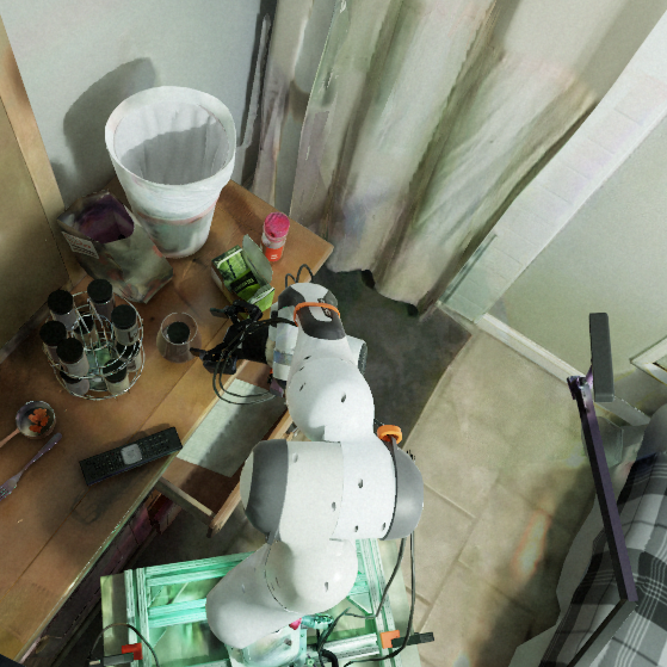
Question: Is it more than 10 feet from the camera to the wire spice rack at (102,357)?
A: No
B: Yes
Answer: A

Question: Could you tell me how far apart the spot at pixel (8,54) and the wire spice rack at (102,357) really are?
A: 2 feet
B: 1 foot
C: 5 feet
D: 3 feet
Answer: A

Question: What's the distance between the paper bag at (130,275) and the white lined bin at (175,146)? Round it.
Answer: 1 foot.

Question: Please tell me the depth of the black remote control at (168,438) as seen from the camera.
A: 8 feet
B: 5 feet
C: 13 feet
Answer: B

